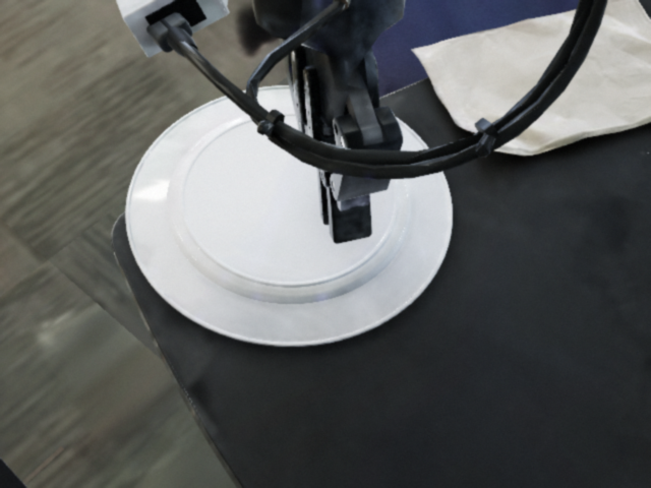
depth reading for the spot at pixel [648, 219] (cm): 65.8
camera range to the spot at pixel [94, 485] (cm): 131.0
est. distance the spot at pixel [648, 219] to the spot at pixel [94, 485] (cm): 85.4
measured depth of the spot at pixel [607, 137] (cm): 69.4
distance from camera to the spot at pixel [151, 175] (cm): 66.2
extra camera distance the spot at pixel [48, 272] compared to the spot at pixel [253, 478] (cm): 92.1
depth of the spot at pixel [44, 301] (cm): 145.4
